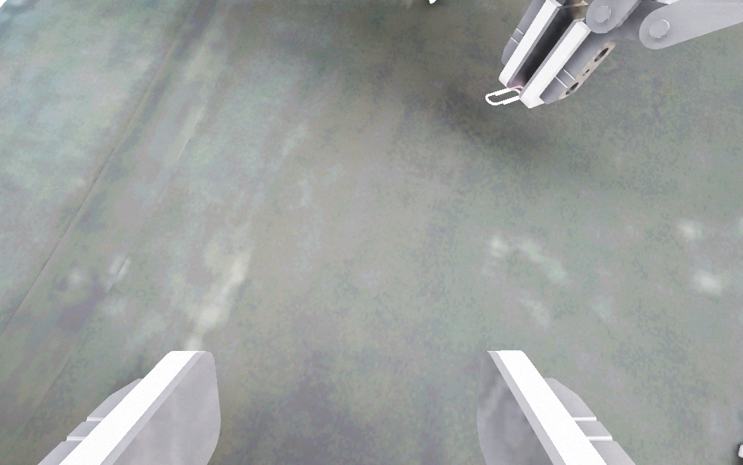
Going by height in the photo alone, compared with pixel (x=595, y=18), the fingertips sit lower.
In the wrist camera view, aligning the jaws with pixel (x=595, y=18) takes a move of 0.08 metres to the right and 0.09 metres up.
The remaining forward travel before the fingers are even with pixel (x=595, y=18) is 0.08 metres.
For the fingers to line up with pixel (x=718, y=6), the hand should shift 0.10 metres to the right.
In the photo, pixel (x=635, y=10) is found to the right of the gripper.
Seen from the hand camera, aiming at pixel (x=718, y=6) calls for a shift up.
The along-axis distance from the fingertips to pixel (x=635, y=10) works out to 0.08 metres.
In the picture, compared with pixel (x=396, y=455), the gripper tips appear higher.
